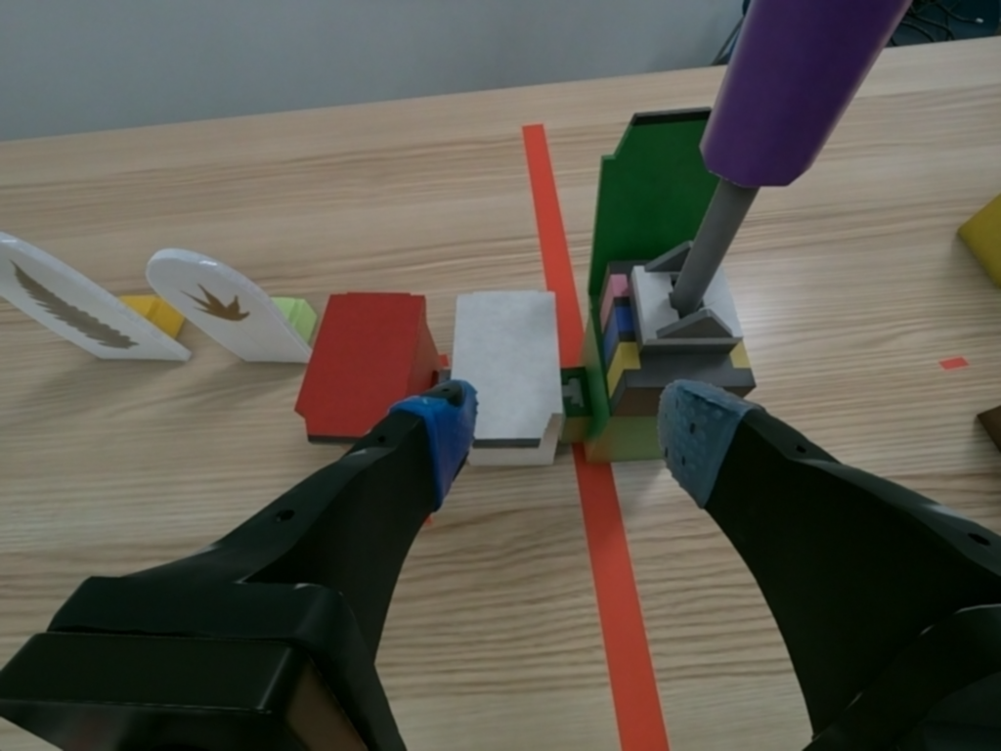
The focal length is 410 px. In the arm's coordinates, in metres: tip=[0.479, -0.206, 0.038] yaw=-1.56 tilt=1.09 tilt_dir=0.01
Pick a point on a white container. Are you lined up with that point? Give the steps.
White container: pixel (529, 414)
Going straight down, the gripper lands at: (546, 481)
Offset right in the image ≈ -0.010 m
Offset up in the image ≈ 0.008 m
Image right, in the arm's axes = (cos(yaw), sin(yaw)) = (cos(-1.56), sin(-1.56)) = (0.011, -1.000)
Image up, in the arm's axes = (-sin(yaw), cos(yaw)) = (1.000, 0.011)
Move = offset right × image right + offset up × image up = -0.010 × (0.011, -1.000) + 0.008 × (1.000, 0.011) = (0.008, 0.010) m
Goal = tip + move = (0.479, -0.206) + (0.008, 0.010) = (0.487, -0.196) m
Distance to move = √(0.008² + 0.010²) = 0.013 m
Lined up (within 0.02 m)? 0.013 < 0.02, so yes
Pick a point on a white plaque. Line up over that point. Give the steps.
White plaque: pixel (243, 325)
Going straight down, the gripper lands at: (546, 481)
Offset right in the image ≈ -0.173 m
Offset up in the image ≈ 0.077 m
Image right, in the arm's axes = (cos(yaw), sin(yaw)) = (cos(-1.56), sin(-1.56)) = (0.011, -1.000)
Image up, in the arm's axes = (-sin(yaw), cos(yaw)) = (1.000, 0.011)
Move = offset right × image right + offset up × image up = -0.173 × (0.011, -1.000) + 0.077 × (1.000, 0.011) = (0.075, 0.174) m
Goal = tip + move = (0.479, -0.206) + (0.075, 0.174) = (0.554, -0.032) m
Distance to move = √(0.075² + 0.174²) = 0.189 m
Lined up already (within 0.02 m)? 0.189 ≥ 0.02, so no
